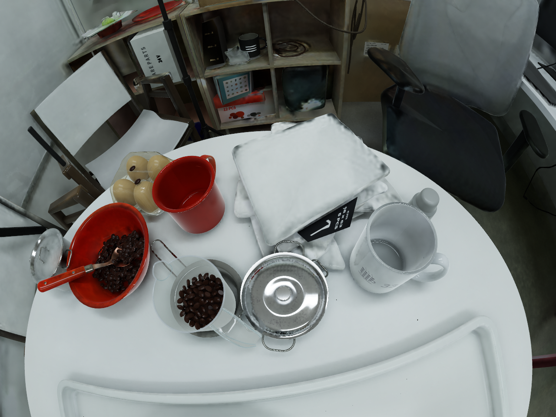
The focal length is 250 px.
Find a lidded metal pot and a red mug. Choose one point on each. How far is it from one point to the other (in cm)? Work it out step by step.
Lidded metal pot: at (268, 302), depth ≈ 26.2 cm
Red mug: at (182, 201), depth ≈ 39.3 cm
Offset across the image ≈ 18.3 cm
Depth offset = 39.3 − 26.2 = 13.1 cm
Straight-line distance = √(offset across the image² + depth offset²) = √(18.3² + 13.1²) = 22.5 cm
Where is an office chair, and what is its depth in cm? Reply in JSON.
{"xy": [449, 61], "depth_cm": 73.6}
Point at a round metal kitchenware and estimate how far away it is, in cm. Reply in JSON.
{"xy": [42, 258], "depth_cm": 28.6}
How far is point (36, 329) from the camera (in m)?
0.287
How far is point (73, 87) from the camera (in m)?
0.789
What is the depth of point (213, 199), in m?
0.331
